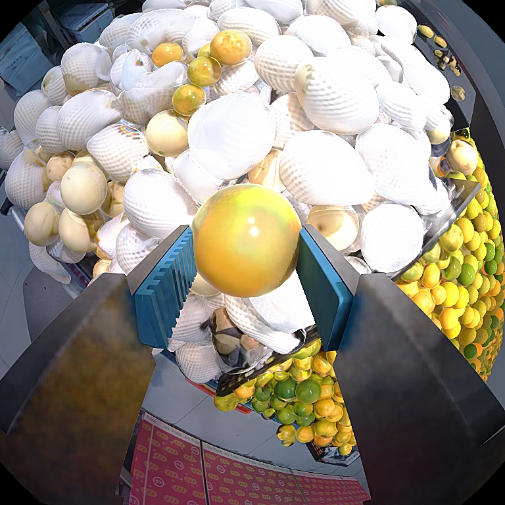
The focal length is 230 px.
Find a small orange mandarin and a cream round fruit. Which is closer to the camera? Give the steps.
Small orange mandarin: at (258, 234), depth ≈ 6.9 cm
Cream round fruit: at (467, 158), depth ≈ 28.4 cm
Depths: 6.9 < 28.4
Closer: small orange mandarin
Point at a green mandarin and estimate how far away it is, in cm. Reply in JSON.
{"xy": [304, 388], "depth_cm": 40.3}
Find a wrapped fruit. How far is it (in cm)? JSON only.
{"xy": [342, 96], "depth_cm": 18.7}
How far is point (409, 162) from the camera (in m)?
0.200
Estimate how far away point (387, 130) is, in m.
0.209
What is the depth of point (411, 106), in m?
0.204
